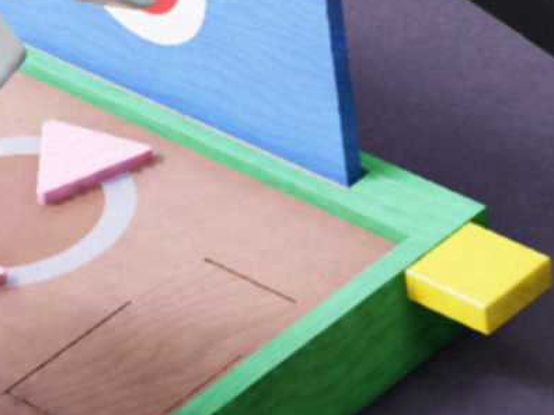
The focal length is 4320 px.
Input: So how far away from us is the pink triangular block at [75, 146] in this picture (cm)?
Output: The depth is 140 centimeters.
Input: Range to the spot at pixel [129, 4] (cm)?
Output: It's roughly 95 centimeters from the lens.
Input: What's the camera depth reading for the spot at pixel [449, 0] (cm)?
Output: Looks like 152 centimeters.
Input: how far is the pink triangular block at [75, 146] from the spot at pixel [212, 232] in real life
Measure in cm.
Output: 6 centimeters
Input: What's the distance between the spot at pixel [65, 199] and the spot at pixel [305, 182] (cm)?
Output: ~8 centimeters
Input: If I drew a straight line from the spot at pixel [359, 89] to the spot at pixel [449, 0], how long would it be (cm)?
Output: About 6 centimeters.
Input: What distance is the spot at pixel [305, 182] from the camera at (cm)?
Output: Its depth is about 137 centimeters.
